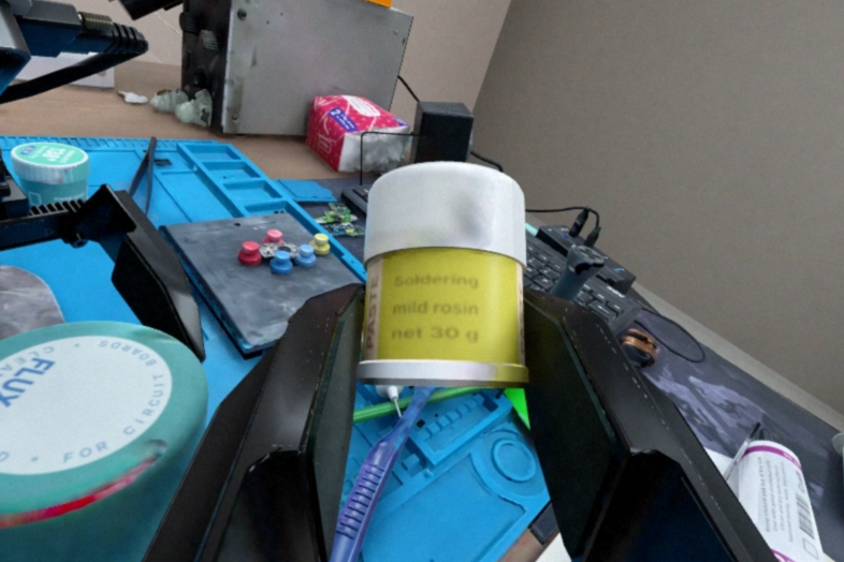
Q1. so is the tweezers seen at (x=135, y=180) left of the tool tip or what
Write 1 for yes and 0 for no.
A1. 1

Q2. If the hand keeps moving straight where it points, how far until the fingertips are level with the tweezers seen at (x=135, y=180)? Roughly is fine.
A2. 25 centimeters

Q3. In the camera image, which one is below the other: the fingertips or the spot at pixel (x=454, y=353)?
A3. the spot at pixel (x=454, y=353)

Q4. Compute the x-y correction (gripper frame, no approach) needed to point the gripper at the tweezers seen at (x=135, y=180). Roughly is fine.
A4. left by 22 centimeters / down by 6 centimeters

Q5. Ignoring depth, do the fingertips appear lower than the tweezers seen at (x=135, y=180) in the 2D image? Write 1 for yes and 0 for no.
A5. 1

